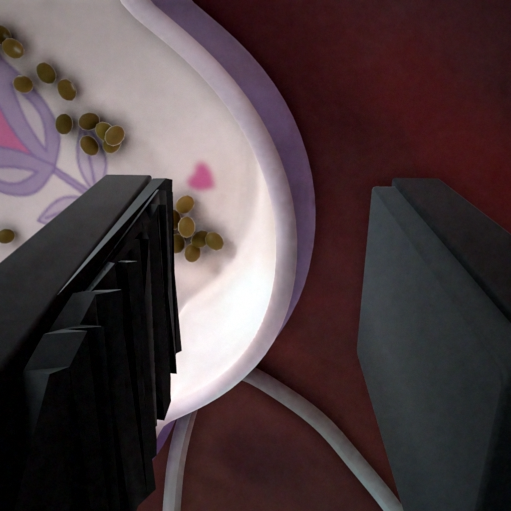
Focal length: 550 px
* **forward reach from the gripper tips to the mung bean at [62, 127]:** 0.051 m
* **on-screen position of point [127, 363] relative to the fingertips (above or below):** Below
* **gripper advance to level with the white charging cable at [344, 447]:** 0.030 m
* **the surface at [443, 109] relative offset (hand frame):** 0.035 m right, 0.019 m up, 0.039 m forward
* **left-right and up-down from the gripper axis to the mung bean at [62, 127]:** 0.046 m left, 0.013 m up
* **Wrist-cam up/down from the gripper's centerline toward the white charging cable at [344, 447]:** Down
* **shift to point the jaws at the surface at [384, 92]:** 0.024 m right, 0.022 m up
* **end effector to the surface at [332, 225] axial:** 0.044 m
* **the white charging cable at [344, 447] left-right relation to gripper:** Right
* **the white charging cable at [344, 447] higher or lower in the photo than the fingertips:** Lower
